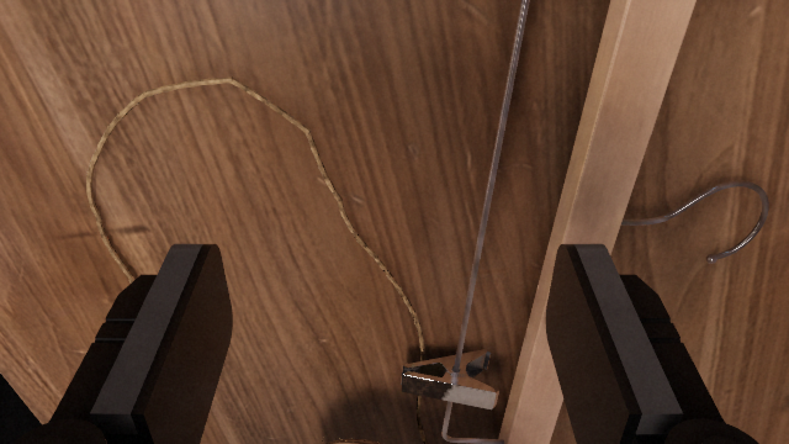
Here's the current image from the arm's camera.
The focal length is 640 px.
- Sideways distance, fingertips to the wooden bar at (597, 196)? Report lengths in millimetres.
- Right by 85 millimetres.
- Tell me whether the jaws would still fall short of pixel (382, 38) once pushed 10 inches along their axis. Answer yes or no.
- No.
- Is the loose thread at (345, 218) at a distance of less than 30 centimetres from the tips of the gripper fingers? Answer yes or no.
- Yes.
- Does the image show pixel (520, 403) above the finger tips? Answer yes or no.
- No.
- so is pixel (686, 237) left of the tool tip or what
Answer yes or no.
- No.
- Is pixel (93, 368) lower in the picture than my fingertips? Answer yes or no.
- Yes.
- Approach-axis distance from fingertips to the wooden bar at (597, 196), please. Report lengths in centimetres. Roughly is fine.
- 14 centimetres.
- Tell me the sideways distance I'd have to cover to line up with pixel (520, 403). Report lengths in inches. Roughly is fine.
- Right by 3 inches.
